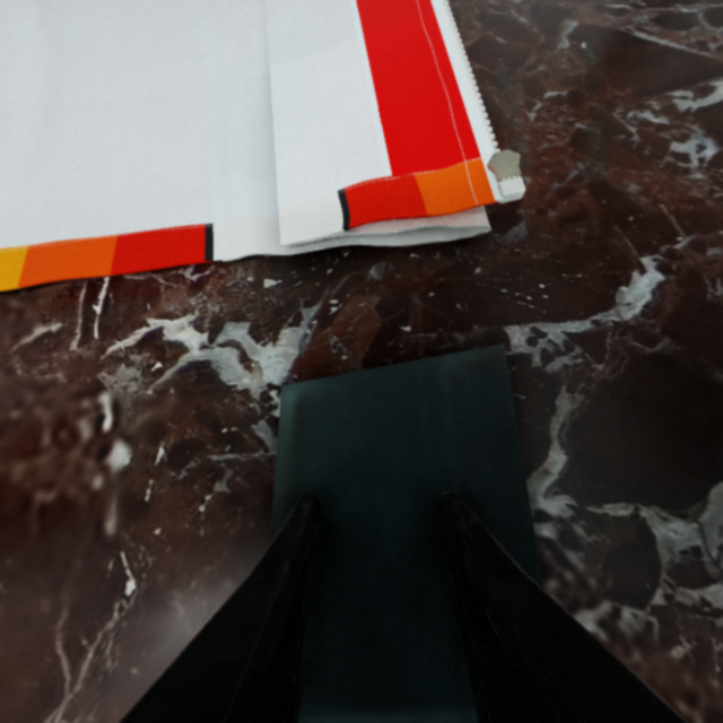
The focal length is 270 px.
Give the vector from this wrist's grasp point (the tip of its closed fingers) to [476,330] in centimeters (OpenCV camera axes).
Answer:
(4.5, -6.6, 2.4)

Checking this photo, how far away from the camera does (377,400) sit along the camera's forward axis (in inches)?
4.23

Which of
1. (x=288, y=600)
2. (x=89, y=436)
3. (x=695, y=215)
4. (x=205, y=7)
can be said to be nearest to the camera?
(x=288, y=600)

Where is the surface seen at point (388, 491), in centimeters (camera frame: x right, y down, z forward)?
(1.0, 4.9, 9.9)

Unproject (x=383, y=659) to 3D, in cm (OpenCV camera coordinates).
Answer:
(0.7, 9.7, 8.6)

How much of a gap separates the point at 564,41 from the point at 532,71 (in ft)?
0.12

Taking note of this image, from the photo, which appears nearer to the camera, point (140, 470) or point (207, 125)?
point (140, 470)

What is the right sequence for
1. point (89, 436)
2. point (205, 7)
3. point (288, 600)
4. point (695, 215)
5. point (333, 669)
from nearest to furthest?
1. point (288, 600)
2. point (333, 669)
3. point (89, 436)
4. point (695, 215)
5. point (205, 7)

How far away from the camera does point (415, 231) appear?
0.396 feet

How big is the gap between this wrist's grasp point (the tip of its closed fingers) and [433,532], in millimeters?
22

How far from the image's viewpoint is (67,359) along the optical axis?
4.63 inches

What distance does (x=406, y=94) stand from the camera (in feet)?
0.40

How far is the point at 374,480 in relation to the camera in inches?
3.93

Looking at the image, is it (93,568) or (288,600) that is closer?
(288,600)

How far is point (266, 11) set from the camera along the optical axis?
153mm

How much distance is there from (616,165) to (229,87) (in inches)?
8.29

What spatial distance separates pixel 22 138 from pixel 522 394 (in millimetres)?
272

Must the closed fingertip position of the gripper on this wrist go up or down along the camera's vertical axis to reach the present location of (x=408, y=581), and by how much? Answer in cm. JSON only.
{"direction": "down", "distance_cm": 2.3}

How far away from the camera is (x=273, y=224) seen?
0.399ft

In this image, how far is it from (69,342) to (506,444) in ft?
0.63

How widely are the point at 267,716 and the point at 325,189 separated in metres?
0.17

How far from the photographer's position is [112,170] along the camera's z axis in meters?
0.13

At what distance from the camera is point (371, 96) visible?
4.87 inches

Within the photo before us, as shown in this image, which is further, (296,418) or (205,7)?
(205,7)

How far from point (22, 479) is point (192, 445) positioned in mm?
67

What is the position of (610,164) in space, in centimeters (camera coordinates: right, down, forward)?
(13.2, -10.5, 14.1)

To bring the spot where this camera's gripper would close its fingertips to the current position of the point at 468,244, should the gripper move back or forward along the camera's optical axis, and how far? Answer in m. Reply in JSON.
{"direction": "forward", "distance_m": 0.035}
